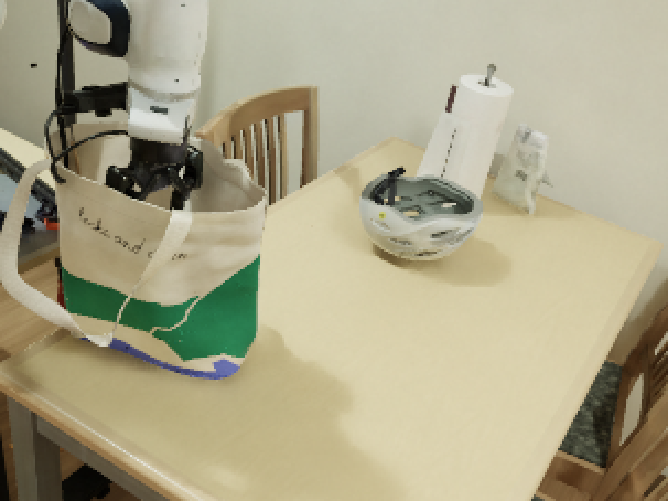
<question>Judge whether the paper towel roll at <468, 146> lies more than 3 metres away from the camera. (Y/N)</question>
<answer>N</answer>
<question>Let me know the depth of the bike helmet at <393, 228>. (Unit: m)</question>
<answer>approx. 1.50 metres</answer>
<question>For this image, determine the depth of the spot at pixel <38, 398>. (Unit: m)</question>
<answer>approx. 1.09 metres</answer>
<question>Using depth, how far is the bike helmet at <393, 228> from the paper towel roll at <468, 146>? (Unit: m)</question>
<answer>approx. 0.34 metres</answer>
<question>What's the camera depth reading for the spot at pixel <382, 404>? (Unit: m)</question>
<answer>approx. 1.20 metres</answer>
<question>The spot at pixel <472, 431> or the spot at pixel <563, 208>: which one is nearer the camera?</question>
<answer>the spot at pixel <472, 431></answer>
